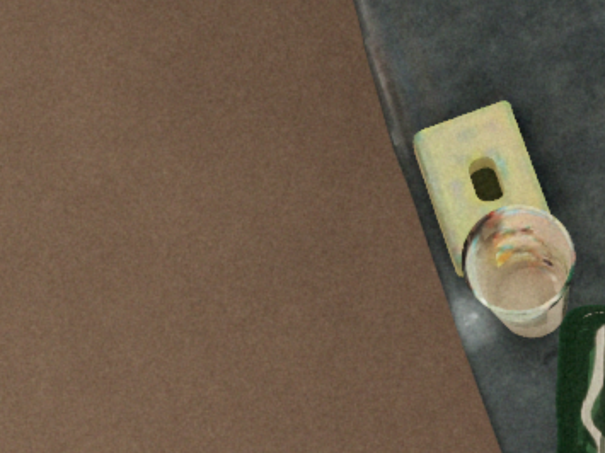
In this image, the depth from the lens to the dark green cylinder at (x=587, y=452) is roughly 2.74 metres.
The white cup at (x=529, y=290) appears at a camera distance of 2.84 metres.
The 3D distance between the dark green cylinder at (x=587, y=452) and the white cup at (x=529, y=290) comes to 0.16 metres.
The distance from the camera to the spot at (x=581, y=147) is 2.88 metres.
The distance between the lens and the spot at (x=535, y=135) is 2.89 metres.
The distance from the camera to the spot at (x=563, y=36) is 2.91 metres.
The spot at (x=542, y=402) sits 2.82 metres from the camera.
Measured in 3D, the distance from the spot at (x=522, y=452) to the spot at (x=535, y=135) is 0.25 metres.
